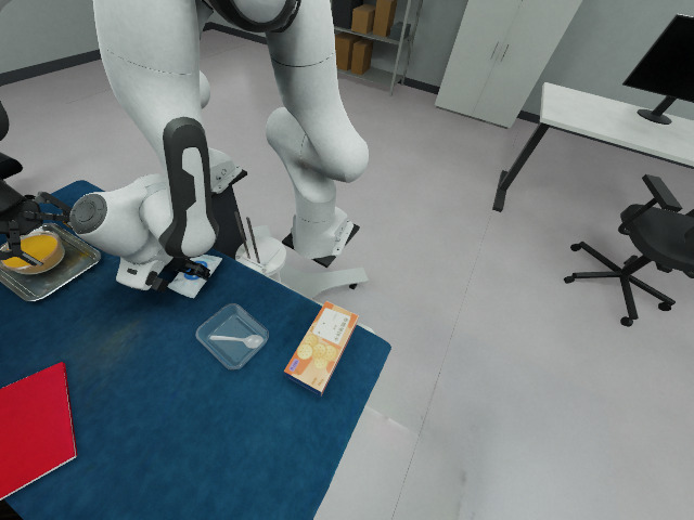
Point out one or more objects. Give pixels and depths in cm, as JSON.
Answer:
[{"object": "food box", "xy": [330, 339], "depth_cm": 65.8}, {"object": "clear plastic container", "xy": [240, 322], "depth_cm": 71.3}]

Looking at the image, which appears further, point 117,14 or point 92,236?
point 92,236

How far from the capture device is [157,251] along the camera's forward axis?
563 millimetres

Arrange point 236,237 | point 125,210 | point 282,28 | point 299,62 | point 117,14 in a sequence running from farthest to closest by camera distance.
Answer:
point 236,237
point 125,210
point 299,62
point 282,28
point 117,14

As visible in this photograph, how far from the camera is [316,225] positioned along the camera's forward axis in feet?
2.510

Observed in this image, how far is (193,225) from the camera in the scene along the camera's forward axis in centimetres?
47.9

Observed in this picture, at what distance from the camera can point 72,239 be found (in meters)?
0.805

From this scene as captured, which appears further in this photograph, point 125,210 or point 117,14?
point 125,210

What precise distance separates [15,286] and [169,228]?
0.591 m

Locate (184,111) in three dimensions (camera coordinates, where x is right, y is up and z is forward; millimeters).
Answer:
(-224, 206, 386)

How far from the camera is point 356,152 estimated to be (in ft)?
1.870

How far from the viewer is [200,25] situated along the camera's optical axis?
1.187 feet

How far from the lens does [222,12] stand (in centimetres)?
31.3

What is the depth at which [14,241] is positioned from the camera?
1.777ft

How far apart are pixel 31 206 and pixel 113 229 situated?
264 mm

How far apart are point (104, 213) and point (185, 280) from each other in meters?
0.327

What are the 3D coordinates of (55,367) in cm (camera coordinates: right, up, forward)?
(-62.6, -23.2, 60.1)

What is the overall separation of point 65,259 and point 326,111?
2.736 ft
